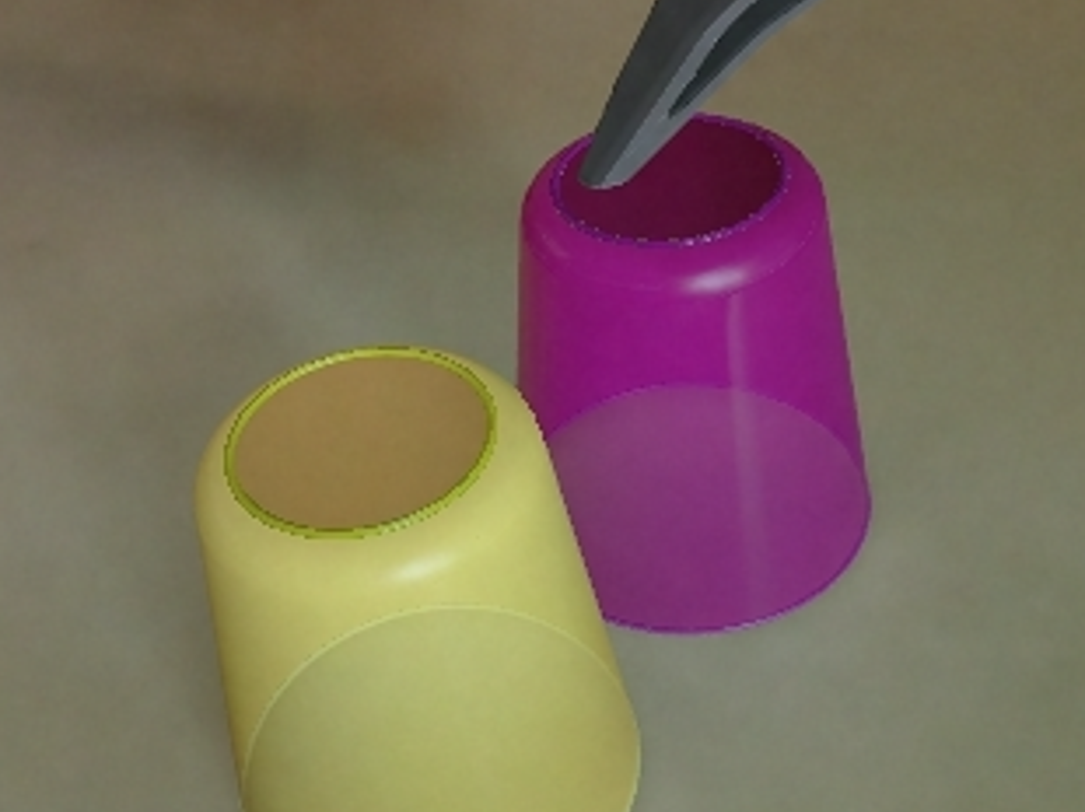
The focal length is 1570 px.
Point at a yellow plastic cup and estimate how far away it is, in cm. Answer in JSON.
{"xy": [407, 663], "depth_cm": 23.7}
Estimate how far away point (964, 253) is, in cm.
39.5
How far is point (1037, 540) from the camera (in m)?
0.321
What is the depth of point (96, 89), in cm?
53.1
